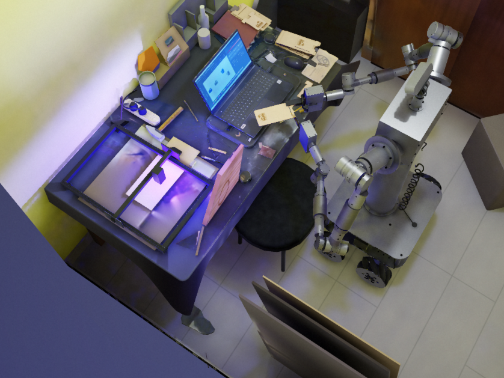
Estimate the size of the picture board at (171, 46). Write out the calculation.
Physical size ≈ 14.2 cm
Endpoints: (162, 34), (179, 57)
Size in the image = sqrt((179 - 162)^2 + (57 - 34)^2) = 29 px
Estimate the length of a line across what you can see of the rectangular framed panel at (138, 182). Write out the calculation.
Physical size ≈ 43.4 cm
Endpoints: (112, 222), (164, 144)
Size in the image = sqrt((164 - 112)^2 + (222 - 144)^2) = 94 px
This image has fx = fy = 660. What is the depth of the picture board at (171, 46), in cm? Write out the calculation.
Distance from the camera = focal length * physical size / size in the image = 660 * 14.2 / 29 = 323.2 cm
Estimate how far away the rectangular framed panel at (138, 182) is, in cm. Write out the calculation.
Distance from the camera = focal length * physical size / size in the image = 660 * 43.4 / 94 = 304.7 cm
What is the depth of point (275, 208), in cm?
326.3
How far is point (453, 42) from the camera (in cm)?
282.4
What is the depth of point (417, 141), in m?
2.581
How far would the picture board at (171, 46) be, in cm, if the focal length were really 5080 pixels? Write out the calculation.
Distance from the camera = focal length * physical size / size in the image = 5080 * 14.2 / 29 = 2487.4 cm
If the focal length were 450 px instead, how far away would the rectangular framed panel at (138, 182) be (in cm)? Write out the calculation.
Distance from the camera = focal length * physical size / size in the image = 450 * 43.4 / 94 = 207.8 cm
